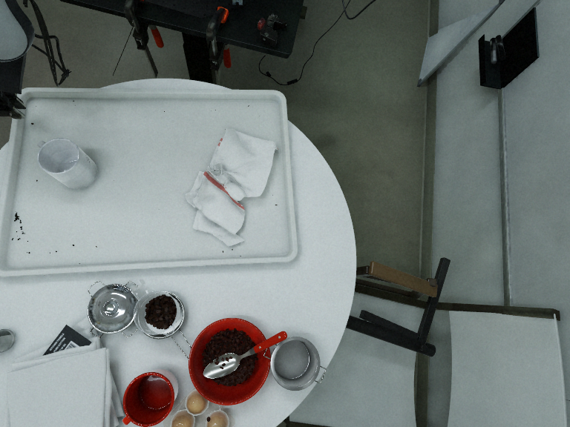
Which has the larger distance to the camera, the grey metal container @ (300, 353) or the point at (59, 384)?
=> the grey metal container @ (300, 353)
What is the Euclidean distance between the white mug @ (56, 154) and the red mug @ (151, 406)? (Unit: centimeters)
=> about 57.8 cm
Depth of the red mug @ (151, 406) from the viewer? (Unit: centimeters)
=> about 70.0 cm
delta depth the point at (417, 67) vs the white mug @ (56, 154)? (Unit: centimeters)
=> about 114.5 cm
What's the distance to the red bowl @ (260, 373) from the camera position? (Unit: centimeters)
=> about 70.7 cm
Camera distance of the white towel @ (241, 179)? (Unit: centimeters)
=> about 80.9 cm
